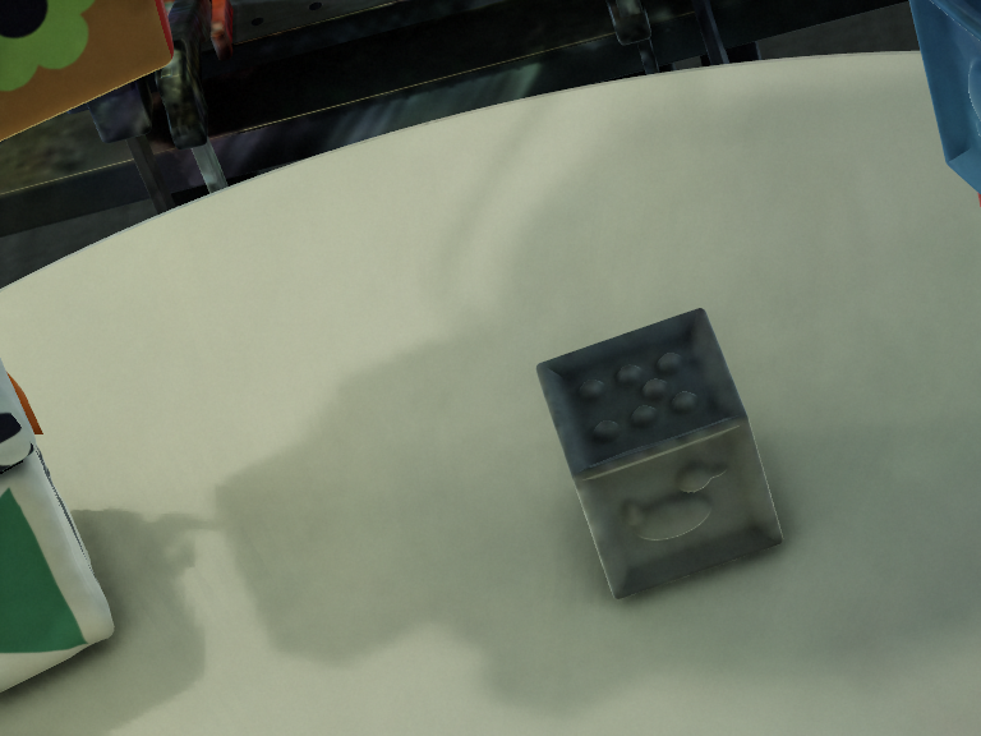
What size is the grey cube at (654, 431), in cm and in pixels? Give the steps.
Actual span: about 7.6 cm
Opposite edges: (621, 334), (702, 570)
Apparent span = sqrt((702 - 621)^2 + (570 - 334)^2) = 250 px
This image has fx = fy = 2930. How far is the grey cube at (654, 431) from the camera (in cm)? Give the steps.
Depth = focal length * actual span / apparent span = 2930 * 7.6 / 250 = 89.1 cm
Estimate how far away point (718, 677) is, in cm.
85.4
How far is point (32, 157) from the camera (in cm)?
122.4
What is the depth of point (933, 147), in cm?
100.6
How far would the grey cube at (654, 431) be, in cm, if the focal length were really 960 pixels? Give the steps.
Depth = focal length * actual span / apparent span = 960 * 7.6 / 250 = 29.2 cm
